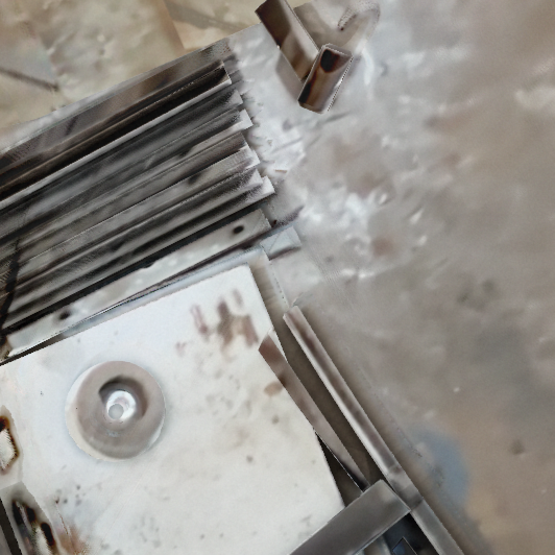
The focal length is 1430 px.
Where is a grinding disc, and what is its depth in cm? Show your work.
Position in the image: (81, 426)
Edges: (64, 411), (165, 411)
Apparent size = 165 - 64 = 101 px
Physical size ≈ 10.0 cm
Distance from the camera = focal length · physical size / apparent size = 1430 · 10.0 / 101 = 141.6 cm
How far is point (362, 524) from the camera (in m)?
1.36
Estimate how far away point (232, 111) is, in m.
1.47
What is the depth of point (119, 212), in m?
1.46
